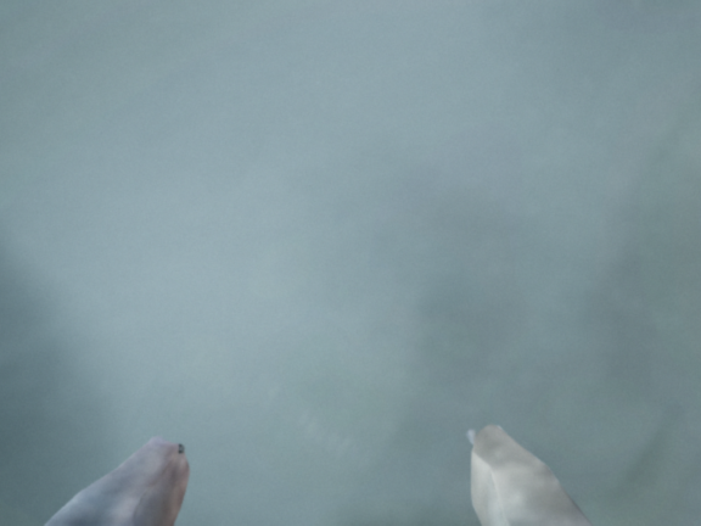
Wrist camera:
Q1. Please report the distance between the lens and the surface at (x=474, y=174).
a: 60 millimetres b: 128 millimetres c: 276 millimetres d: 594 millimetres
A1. c

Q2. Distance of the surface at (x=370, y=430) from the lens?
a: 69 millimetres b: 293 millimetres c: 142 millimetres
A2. b

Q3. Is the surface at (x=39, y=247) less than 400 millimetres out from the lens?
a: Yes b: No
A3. a

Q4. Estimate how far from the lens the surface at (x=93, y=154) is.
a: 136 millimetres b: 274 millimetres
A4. b

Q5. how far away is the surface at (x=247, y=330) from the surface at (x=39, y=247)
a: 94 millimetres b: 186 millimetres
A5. a

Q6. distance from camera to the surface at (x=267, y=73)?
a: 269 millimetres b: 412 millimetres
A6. a

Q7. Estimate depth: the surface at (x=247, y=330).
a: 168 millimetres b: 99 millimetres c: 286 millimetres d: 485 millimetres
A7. c

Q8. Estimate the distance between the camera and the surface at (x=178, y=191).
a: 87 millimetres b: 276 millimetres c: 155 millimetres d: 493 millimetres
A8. b

